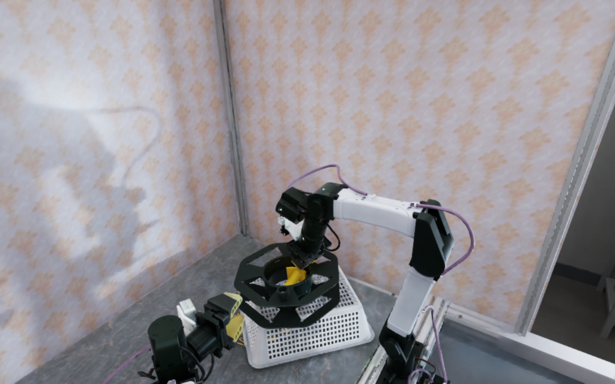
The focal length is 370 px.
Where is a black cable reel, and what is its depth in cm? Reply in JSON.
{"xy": [277, 272], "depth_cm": 99.3}
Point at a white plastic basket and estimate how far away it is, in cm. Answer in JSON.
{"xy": [259, 357], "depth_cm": 93.6}
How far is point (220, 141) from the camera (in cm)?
132.7
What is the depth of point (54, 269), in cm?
93.2
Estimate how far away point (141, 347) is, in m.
0.999
